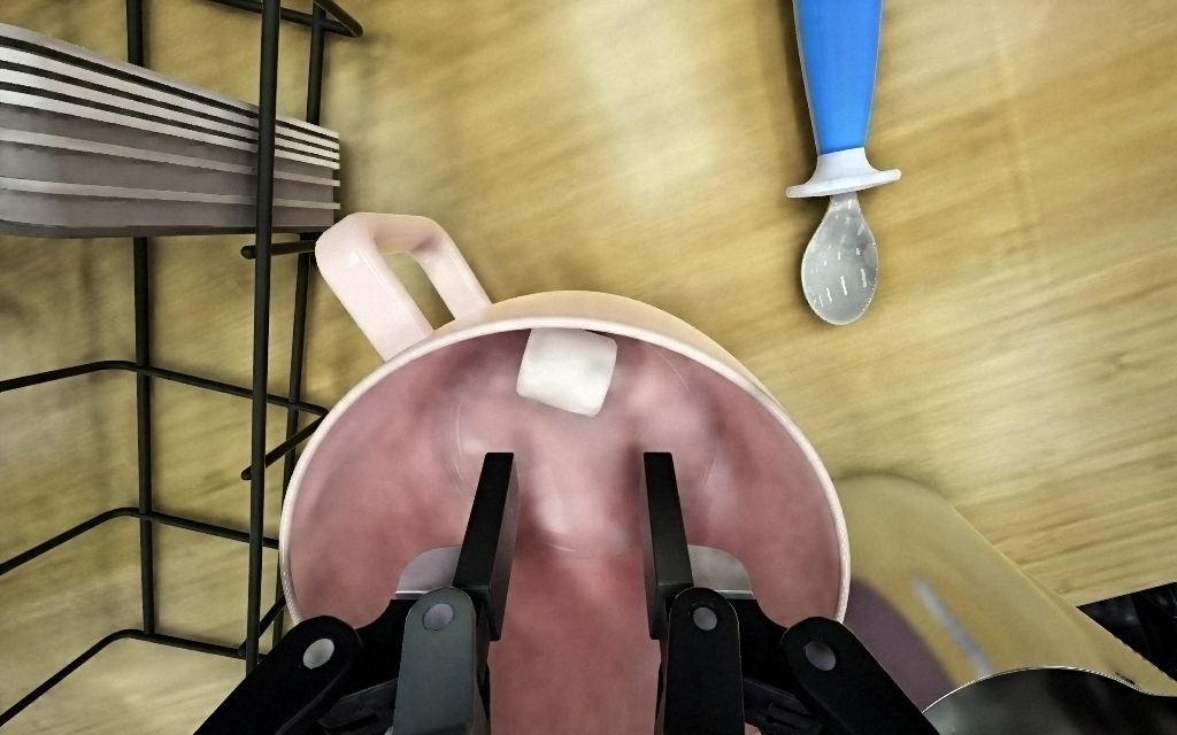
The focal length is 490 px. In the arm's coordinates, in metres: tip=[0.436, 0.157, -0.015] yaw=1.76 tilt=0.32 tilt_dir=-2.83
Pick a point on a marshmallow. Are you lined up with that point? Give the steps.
Marshmallow: at (569, 385)
Where the gripper would land: (586, 407)
Gap right in the image ≈ -0.005 m
Gap up in the image ≈ 0.017 m
Image right, in the arm's axes = (cos(yaw), sin(yaw)) = (cos(1.76), sin(1.76)) = (-0.188, 0.982)
Image up, in the arm's axes = (-sin(yaw), cos(yaw)) = (-0.982, -0.188)
Move = gap right · image right + gap up · image up = -0.005 · (-0.188, 0.982) + 0.017 · (-0.982, -0.188) = (-0.016, -0.008) m
New position = tip + move = (0.436, 0.157) + (-0.016, -0.008) = (0.420, 0.149) m
Distance to move = √((-0.016)² + (-0.008)²) = 0.018 m
Lined up (within 0.02 m)? 0.018 < 0.02, so yes
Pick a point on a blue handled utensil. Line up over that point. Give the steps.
Blue handled utensil: at (832, 85)
Where the gripper would land: (586, 407)
Gap right in the image ≈ 0.072 m
Gap up in the image ≈ 0.104 m
Image right, in the arm's axes = (cos(yaw), sin(yaw)) = (cos(1.76), sin(1.76)) = (-0.188, 0.982)
Image up, in the arm's axes = (-sin(yaw), cos(yaw)) = (-0.982, -0.188)
Move = gap right · image right + gap up · image up = 0.072 · (-0.188, 0.982) + 0.104 · (-0.982, -0.188) = (-0.116, 0.051) m
New position = tip + move = (0.436, 0.157) + (-0.116, 0.051) = (0.320, 0.208) m
Distance to move = √((-0.116)² + 0.051²) = 0.127 m
Lined up before moving (within 0.02 m)? 0.127 ≥ 0.02, so no
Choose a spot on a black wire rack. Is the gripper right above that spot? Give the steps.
Black wire rack: at (262, 216)
Where the gripper would land: (586, 407)
Gap right in the image ≈ -0.080 m
Gap up in the image ≈ 0.067 m
Image right, in the arm's axes = (cos(yaw), sin(yaw)) = (cos(1.76), sin(1.76)) = (-0.188, 0.982)
Image up, in the arm's axes = (-sin(yaw), cos(yaw)) = (-0.982, -0.188)
Move = gap right · image right + gap up · image up = -0.080 · (-0.188, 0.982) + 0.067 · (-0.982, -0.188) = (-0.051, -0.091) m
New position = tip + move = (0.436, 0.157) + (-0.051, -0.091) = (0.385, 0.066) m
Distance to move = √((-0.051)² + (-0.091)²) = 0.104 m
Lined up (within 0.02 m)? 0.104 ≥ 0.02, so no
